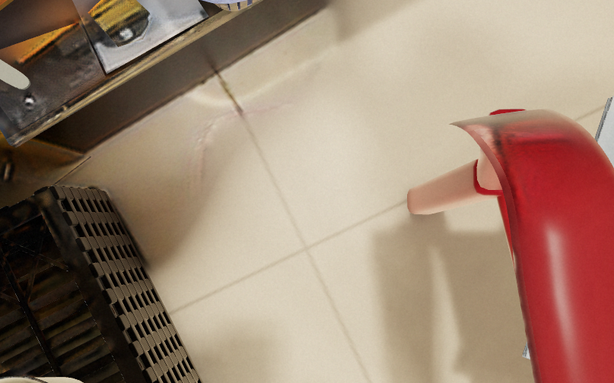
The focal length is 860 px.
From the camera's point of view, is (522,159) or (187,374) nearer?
(522,159)

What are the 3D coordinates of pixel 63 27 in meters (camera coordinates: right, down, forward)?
(-0.189, -0.127, 0.662)

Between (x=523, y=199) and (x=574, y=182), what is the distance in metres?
0.022

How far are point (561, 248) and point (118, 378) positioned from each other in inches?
15.77

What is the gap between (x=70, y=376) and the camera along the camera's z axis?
0.640 metres

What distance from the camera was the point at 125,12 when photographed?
66.4cm

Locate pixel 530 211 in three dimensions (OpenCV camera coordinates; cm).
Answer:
(8.9, 0.8, 34.6)

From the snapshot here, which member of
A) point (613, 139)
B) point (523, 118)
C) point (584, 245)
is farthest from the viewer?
point (613, 139)

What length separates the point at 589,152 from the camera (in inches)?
14.44

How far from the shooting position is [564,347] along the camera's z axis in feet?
1.103

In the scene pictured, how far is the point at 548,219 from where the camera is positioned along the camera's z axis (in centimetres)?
34.4

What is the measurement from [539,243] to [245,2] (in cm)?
38.8

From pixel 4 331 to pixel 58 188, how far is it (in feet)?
0.393

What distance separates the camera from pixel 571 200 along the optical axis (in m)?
0.346

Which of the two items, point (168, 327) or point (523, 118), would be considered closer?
point (523, 118)

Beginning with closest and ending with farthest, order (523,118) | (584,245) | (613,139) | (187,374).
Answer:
(584,245) → (523,118) → (613,139) → (187,374)

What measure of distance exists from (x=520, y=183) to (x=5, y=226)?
43.0cm

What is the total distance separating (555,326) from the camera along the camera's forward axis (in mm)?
338

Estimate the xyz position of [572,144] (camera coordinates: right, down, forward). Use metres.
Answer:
(0.113, -0.020, 0.371)

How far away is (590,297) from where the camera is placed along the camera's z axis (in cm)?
33.9

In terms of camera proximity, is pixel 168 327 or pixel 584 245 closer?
pixel 584 245

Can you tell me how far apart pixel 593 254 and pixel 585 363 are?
42 mm

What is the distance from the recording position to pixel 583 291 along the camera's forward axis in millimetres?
339
